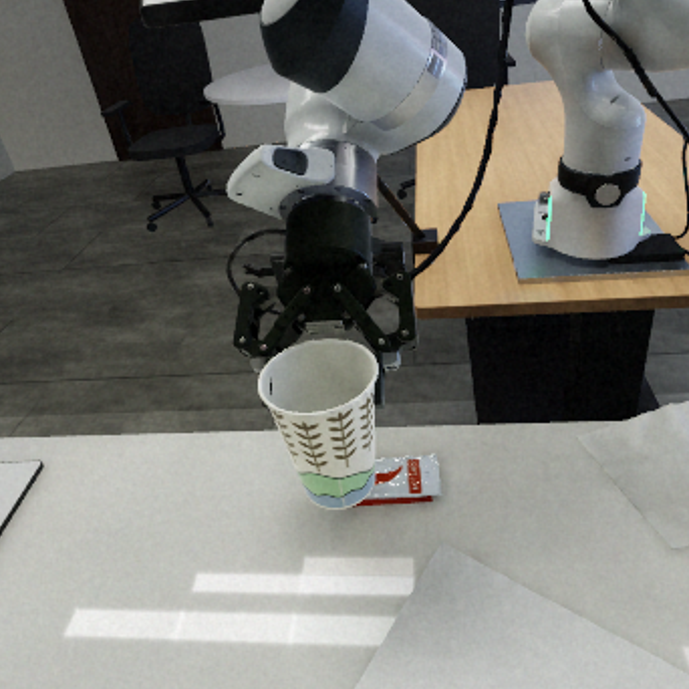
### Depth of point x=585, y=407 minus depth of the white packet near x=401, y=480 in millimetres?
581

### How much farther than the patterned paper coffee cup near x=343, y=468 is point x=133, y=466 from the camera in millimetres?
149

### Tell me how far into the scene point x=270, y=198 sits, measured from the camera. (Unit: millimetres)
475

